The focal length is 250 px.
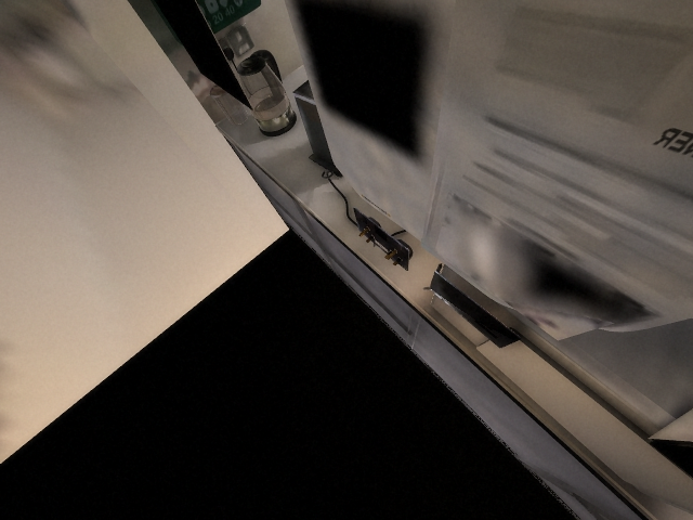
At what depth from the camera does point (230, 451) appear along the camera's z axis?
1.36 meters

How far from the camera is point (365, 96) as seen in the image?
9.81 inches

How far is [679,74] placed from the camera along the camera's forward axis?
0.10m

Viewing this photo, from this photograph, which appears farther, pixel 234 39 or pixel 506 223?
pixel 234 39

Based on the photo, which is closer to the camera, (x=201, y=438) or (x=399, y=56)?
(x=399, y=56)

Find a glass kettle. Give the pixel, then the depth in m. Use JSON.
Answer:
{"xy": [258, 87], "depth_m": 0.908}

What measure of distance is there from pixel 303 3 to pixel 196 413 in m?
1.90

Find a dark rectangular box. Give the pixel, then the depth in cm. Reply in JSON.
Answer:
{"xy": [494, 334], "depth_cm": 39.7}

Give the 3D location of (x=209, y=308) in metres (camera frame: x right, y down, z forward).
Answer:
(-0.983, 0.346, 1.798)

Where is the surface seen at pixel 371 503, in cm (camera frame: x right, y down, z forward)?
(11.8, 112.4, 115.8)

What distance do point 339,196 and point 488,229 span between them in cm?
65.0

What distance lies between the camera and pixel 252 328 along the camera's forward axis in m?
1.66

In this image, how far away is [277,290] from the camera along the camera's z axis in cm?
175.4

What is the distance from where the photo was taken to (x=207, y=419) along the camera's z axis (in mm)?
1461

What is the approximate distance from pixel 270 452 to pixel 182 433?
1.840ft

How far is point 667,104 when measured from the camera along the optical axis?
0.11m

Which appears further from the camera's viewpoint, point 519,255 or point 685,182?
point 519,255

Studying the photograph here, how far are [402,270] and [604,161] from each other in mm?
551

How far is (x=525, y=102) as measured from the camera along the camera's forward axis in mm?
146
